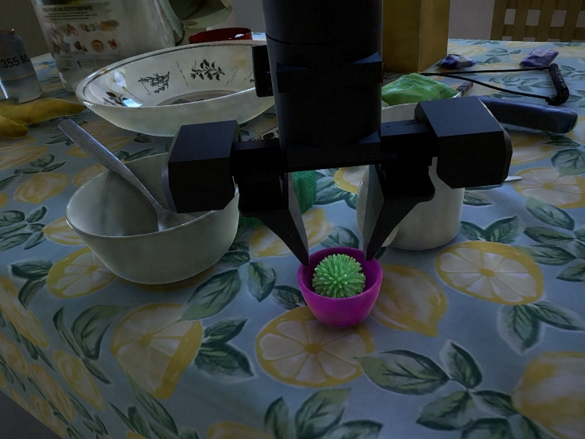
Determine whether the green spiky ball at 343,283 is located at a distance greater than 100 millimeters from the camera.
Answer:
Yep
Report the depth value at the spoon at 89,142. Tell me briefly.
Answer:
Around 450 millimeters.
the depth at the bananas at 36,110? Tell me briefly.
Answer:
Around 744 millimeters.
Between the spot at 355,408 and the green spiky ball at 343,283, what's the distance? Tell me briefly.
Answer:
Around 84 millimeters.
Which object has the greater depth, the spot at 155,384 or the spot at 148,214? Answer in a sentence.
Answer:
It would be the spot at 148,214.
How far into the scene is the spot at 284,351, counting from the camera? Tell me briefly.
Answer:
About 315 millimeters from the camera.
